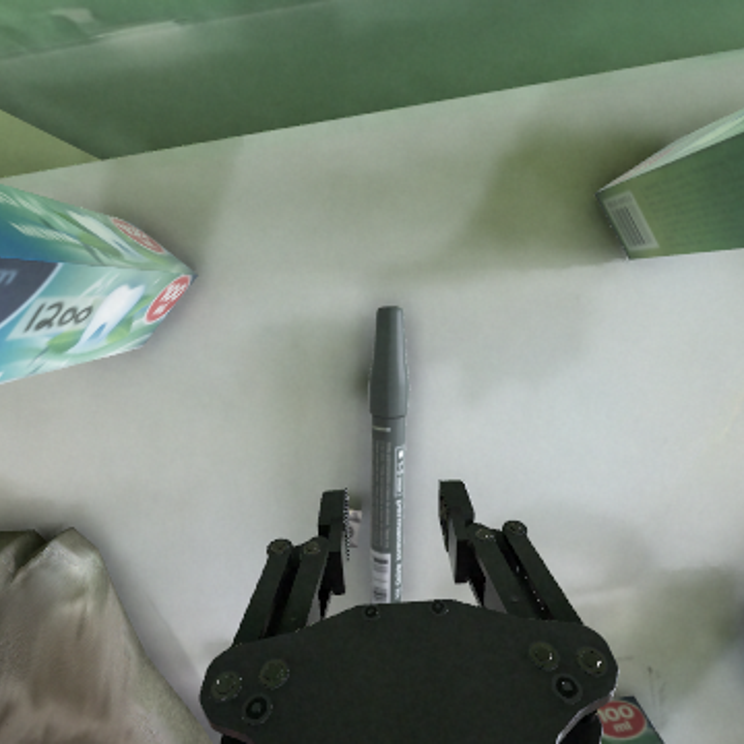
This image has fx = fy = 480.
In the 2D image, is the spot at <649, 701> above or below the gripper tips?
The spot at <649, 701> appears below the gripper tips in the 2D image.
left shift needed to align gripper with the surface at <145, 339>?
Yes.
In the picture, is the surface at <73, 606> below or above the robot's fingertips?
In the picture, the surface at <73, 606> is below the robot's fingertips.
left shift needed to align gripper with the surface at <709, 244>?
No.
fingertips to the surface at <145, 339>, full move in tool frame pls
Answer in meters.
Shift 0.100 m left, 0.042 m up and 0.054 m forward.
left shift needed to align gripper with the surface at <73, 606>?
Yes.
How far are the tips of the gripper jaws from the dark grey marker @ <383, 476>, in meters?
Distance is 0.027 m.
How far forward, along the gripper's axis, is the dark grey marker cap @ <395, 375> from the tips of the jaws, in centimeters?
Something like 3.7 cm.
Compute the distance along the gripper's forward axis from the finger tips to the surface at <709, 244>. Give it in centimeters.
Close to 1.4 cm.
